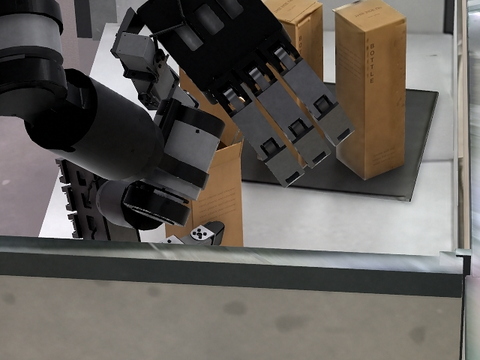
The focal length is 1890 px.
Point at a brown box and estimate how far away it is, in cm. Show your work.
Location: (361, 65)
Opposite edges: (335, 90), (405, 88)
Size in pixels = sqrt((405 - 335)^2 + (90 - 88)^2) = 70 px
Actual size: about 8.7 cm
Depth = focal length * actual size / size in pixels = 1890 * 8.7 / 70 = 234.9 cm
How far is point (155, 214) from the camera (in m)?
1.751
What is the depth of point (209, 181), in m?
2.025
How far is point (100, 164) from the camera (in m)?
1.642
